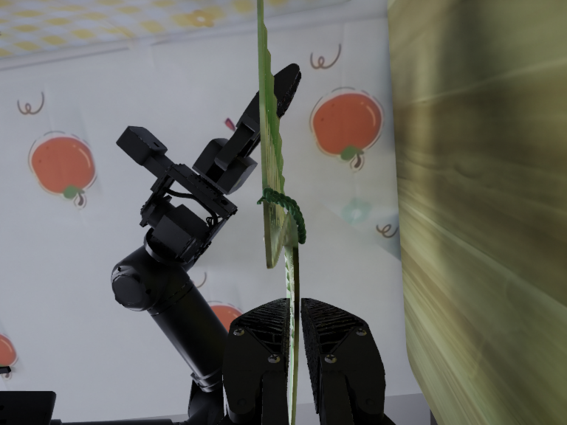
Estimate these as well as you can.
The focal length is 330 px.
Would you say the green folding fan near (277, 221) or the spot at (184, 84) is farther from the camera?
spot at (184, 84)
Which of these two is further from the camera: the spot at (550, 414), the spot at (300, 29)?
spot at (300, 29)
closer one? the spot at (19, 392) / the spot at (500, 362)
spot at (500, 362)
I'd like the distance from the camera to the spot at (420, 250). Answer in cm.
45.2
Say the depth of the spot at (393, 205). Answer in cm.
54.2
